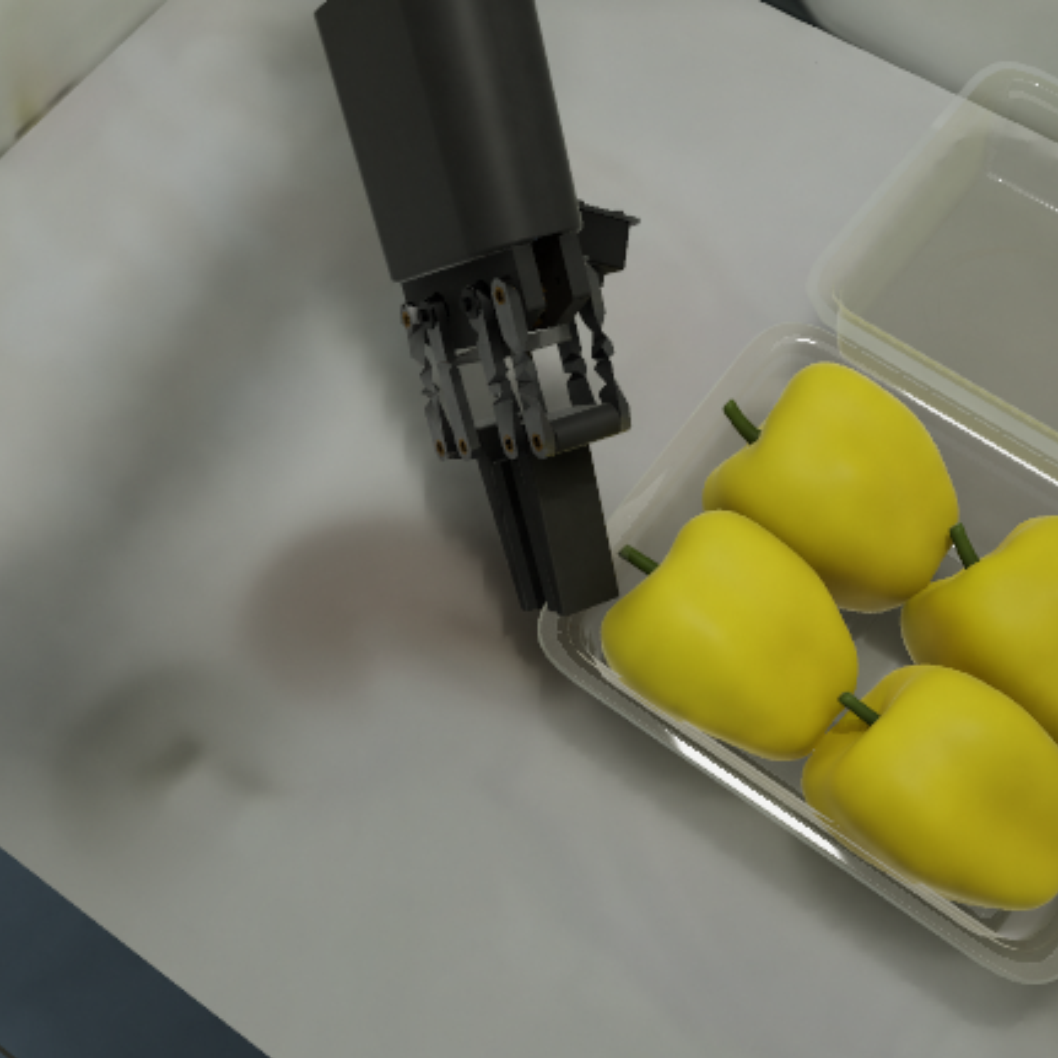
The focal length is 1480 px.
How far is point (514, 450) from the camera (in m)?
0.482
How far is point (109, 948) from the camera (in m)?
1.260
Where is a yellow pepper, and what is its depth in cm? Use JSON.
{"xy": [938, 776], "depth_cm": 45.8}
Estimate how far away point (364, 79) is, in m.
0.482
